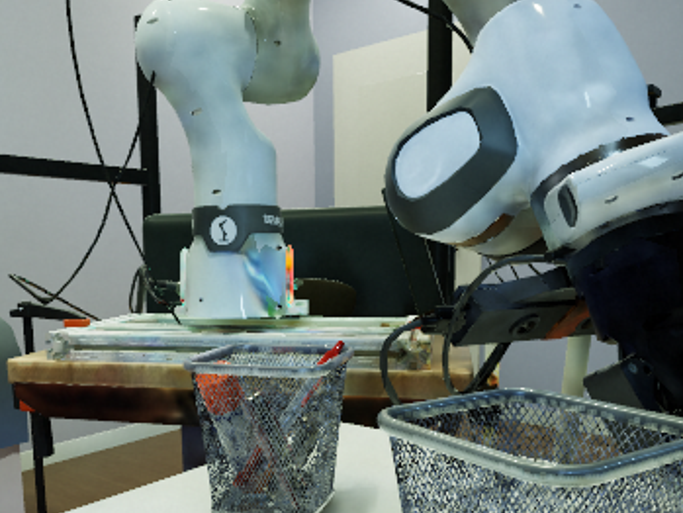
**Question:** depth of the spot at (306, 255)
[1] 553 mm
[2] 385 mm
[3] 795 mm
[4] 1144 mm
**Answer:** 4

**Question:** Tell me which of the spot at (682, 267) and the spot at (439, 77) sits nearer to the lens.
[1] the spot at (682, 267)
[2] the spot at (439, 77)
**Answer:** 1

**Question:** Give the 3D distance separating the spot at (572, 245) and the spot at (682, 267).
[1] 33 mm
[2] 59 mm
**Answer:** 2

